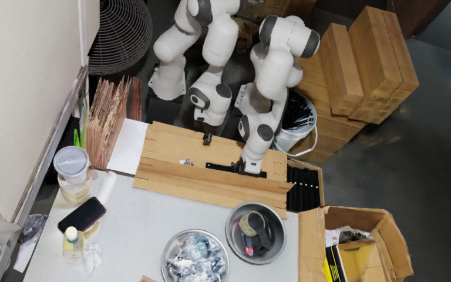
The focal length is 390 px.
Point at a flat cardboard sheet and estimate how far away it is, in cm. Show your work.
Location: (158, 182)
Opposite edges: (136, 173), (284, 204)
Span in pixels = sqrt((284 - 136)**2 + (204 - 173)**2) = 151 px
Actual span ~ 66.7 cm
Depth = focal length * actual span / span in pixels = 390 * 66.7 / 151 = 172.3 cm
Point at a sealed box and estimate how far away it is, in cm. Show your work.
Location: (379, 31)
Opposite edges: (370, 50), (390, 44)
Span in pixels = sqrt((390 - 370)**2 + (50 - 44)**2) = 21 px
Actual span ~ 11.5 cm
Depth = focal length * actual span / span in pixels = 390 * 11.5 / 21 = 213.6 cm
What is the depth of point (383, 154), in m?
3.175
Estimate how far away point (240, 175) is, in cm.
165.0
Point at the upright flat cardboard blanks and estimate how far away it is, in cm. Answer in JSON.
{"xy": [101, 130], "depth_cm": 149.7}
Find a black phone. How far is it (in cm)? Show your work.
Location: (87, 212)
Opposite edges: (74, 209), (88, 227)
Span in pixels = sqrt((88 - 74)**2 + (227 - 209)**2) = 23 px
Actual span ~ 8.4 cm
Depth = focal length * actual span / span in pixels = 390 * 8.4 / 23 = 142.4 cm
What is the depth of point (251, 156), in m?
1.554
